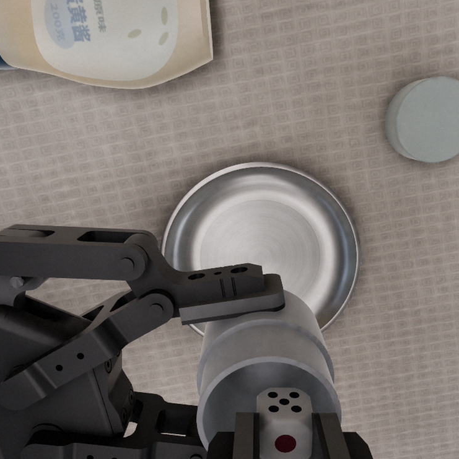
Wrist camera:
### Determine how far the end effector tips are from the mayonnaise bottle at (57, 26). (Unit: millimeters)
231 millimeters.

